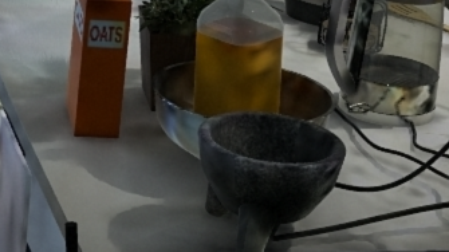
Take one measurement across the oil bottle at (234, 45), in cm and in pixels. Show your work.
Actual size ~ 12.7 cm
Endpoints: (196, 44), (282, 48)
Size in the image = sqrt((282 - 196)**2 + (48 - 44)**2) = 86 px
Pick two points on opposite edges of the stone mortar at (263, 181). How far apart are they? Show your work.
Actual size ~ 17.0 cm
Endpoints: (208, 181), (336, 181)
Size in the image = 336 - 208 = 128 px
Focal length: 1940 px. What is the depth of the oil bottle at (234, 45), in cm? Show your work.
Depth = focal length * actual size / size in the image = 1940 * 12.7 / 86 = 286.5 cm
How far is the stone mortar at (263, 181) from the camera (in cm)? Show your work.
Depth = focal length * actual size / size in the image = 1940 * 17.0 / 128 = 257.7 cm
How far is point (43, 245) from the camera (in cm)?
363.4
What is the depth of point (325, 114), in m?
2.780
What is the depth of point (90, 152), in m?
2.830
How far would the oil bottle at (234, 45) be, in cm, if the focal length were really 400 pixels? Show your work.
Depth = focal length * actual size / size in the image = 400 * 12.7 / 86 = 59.1 cm
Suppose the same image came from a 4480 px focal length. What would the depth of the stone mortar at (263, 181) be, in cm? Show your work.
Depth = focal length * actual size / size in the image = 4480 * 17.0 / 128 = 595.0 cm
